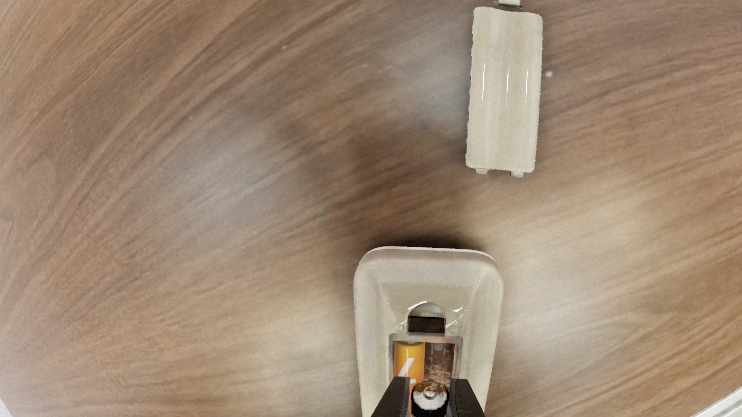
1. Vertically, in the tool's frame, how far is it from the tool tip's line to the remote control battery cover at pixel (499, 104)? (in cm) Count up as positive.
7.0
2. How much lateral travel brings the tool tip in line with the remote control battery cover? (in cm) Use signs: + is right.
2.0
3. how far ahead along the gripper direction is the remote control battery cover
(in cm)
5.7
